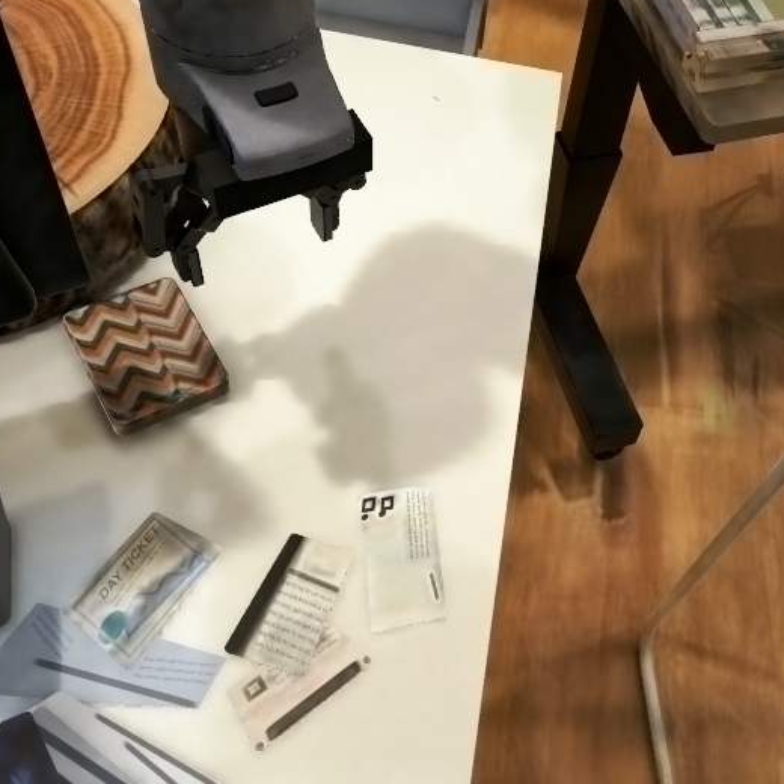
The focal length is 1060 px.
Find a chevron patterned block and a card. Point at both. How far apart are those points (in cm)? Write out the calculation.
Chevron patterned block: at (118, 350), depth: about 72.4 cm
Card: at (127, 611), depth: about 63.7 cm
Gap across the image: about 16.2 cm
Depth gap = 72.4 - 63.7 = 8.7 cm
Straight-line distance = sqrt(gap across the image^2 + depth gap^2) = sqrt(16.2^2 + 8.7^2) = 18.4 cm
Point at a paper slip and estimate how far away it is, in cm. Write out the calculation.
Pixel: (388, 528)
Opposite edges: (394, 490), (409, 625)
Span in pixels = sqrt((409 - 394)^2 + (625 - 490)^2) = 136 px
Real span: about 9.3 cm
Depth = focal length * real span / span in pixels = 1060 * 9.3 / 136 = 72.5 cm
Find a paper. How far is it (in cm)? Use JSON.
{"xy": [50, 670], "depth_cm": 61.3}
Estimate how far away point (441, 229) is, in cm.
84.4
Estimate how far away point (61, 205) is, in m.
0.58
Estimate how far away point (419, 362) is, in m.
0.77
